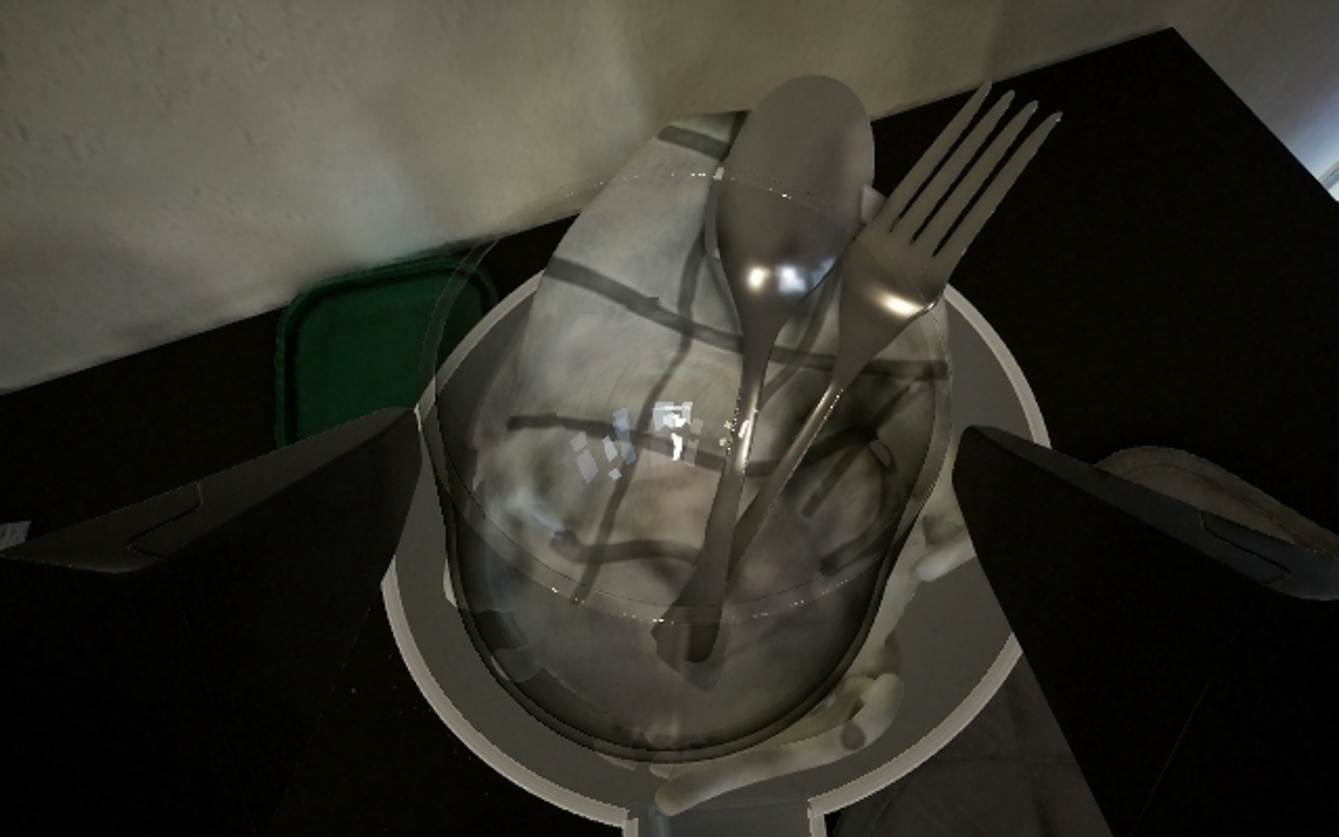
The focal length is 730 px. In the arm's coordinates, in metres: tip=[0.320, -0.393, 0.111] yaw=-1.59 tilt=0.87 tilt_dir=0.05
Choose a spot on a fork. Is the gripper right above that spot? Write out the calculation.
Fork: pixel (934, 277)
Where the gripper would land: (694, 559)
Error right in the picture ≈ 0.052 m
Error up in the picture ≈ 0.049 m
Picture right, in the arm's axes = (cos(yaw), sin(yaw)) = (cos(-1.59), sin(-1.59)) = (-0.019, -1.000)
Picture up, in the arm's axes = (-sin(yaw), cos(yaw)) = (1.000, -0.019)
Move = error right * picture right + error up * picture up = 0.052 * (-0.019, -1.000) + 0.049 * (1.000, -0.019) = (0.048, -0.053) m
New position = tip + move = (0.320, -0.393) + (0.048, -0.053) = (0.368, -0.446) m
Distance to move = sqrt(0.048^2 + (-0.053)^2) = 0.072 m
Lined up (within 0.02 m)? 0.072 >= 0.02, so no
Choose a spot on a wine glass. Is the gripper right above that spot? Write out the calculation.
Wine glass: pixel (649, 369)
Where the gripper would land: (694, 559)
Error right in the picture ≈ -0.011 m
Error up in the picture ≈ 0.042 m
Picture right, in the arm's axes = (cos(yaw), sin(yaw)) = (cos(-1.59), sin(-1.59)) = (-0.019, -1.000)
Picture up, in the arm's axes = (-sin(yaw), cos(yaw)) = (1.000, -0.019)
Move = error right * picture right + error up * picture up = -0.011 * (-0.019, -1.000) + 0.042 * (1.000, -0.019) = (0.042, 0.010) m
New position = tip + move = (0.320, -0.393) + (0.042, 0.010) = (0.362, -0.383) m
Distance to move = sqrt(0.042^2 + 0.010^2) = 0.043 m
Lined up (within 0.02 m)? 0.043 >= 0.02, so no
